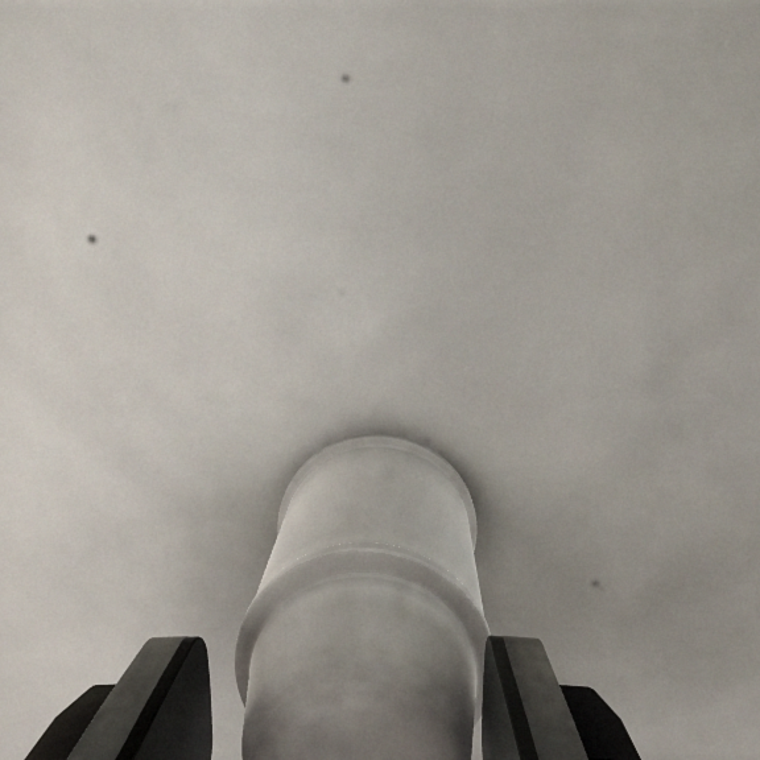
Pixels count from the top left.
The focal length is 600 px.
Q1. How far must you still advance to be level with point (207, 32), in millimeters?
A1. 61 mm

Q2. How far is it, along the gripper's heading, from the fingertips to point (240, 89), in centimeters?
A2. 6.1 cm

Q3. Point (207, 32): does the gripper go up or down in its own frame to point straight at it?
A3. up

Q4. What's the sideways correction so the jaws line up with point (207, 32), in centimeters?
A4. 3.1 cm to the left

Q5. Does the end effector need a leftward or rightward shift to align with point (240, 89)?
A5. left

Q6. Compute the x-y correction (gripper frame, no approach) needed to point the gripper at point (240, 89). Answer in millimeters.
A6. 25 mm to the left / 92 mm up

